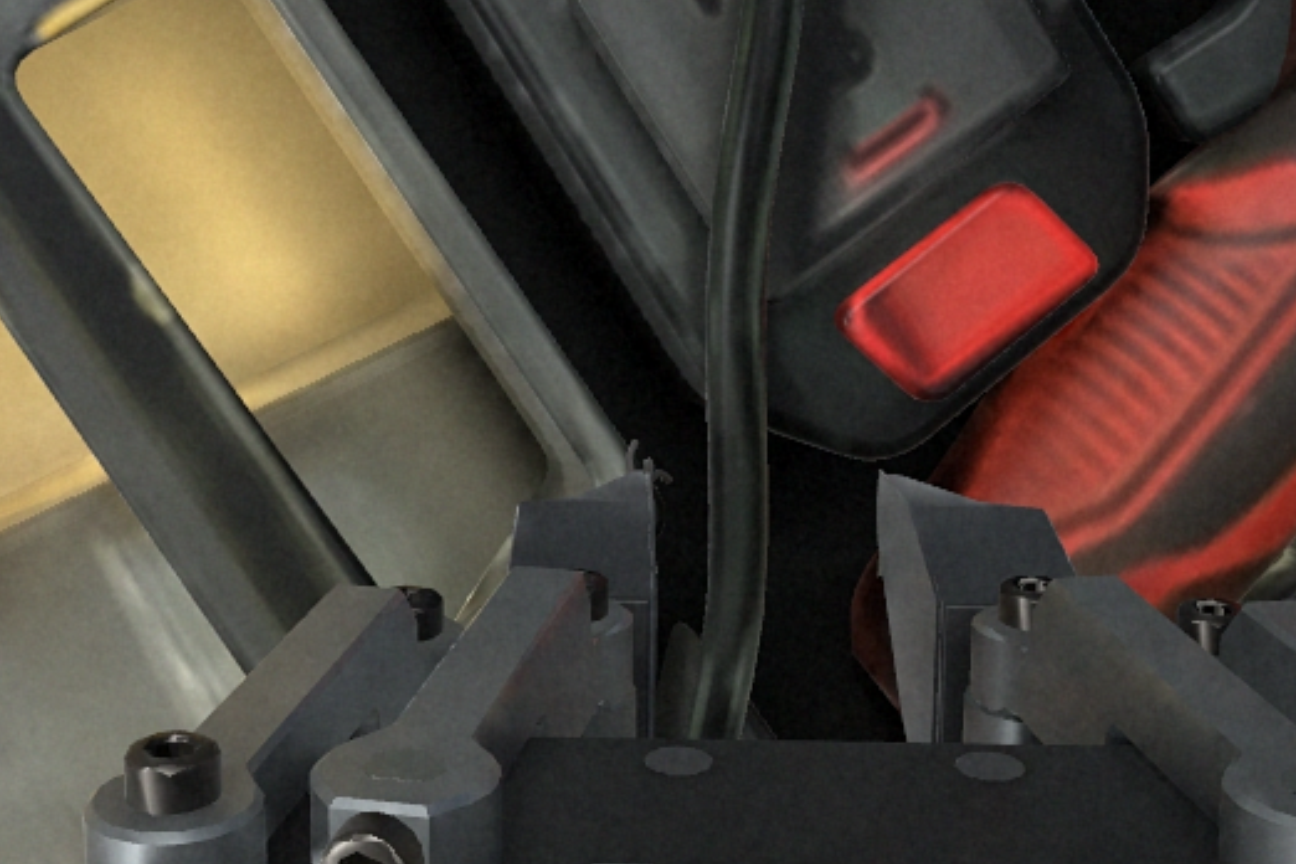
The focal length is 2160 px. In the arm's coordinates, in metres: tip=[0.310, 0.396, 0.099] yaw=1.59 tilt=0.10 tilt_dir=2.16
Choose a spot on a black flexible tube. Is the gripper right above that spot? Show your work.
Black flexible tube: at (731, 607)
Where the gripper would land: (714, 419)
Gap right in the picture ≈ 0.003 m
Gap up in the picture ≈ -0.026 m
Picture right, in the arm's axes = (cos(yaw), sin(yaw)) = (cos(1.59), sin(1.59)) = (-0.019, 1.000)
Picture up, in the arm's axes = (-sin(yaw), cos(yaw)) = (-1.000, -0.019)
Move = gap right × picture right + gap up × picture up = 0.003 × (-0.019, 1.000) + (-0.026) × (-1.000, -0.019) = (0.026, 0.003) m
Target = tip + move = (0.310, 0.396) + (0.026, 0.003) = (0.336, 0.399) m
Length of the move = √(0.026² + 0.003²) = 0.026 m
Lined up (within 0.02 m)? 0.026 ≥ 0.02, so no
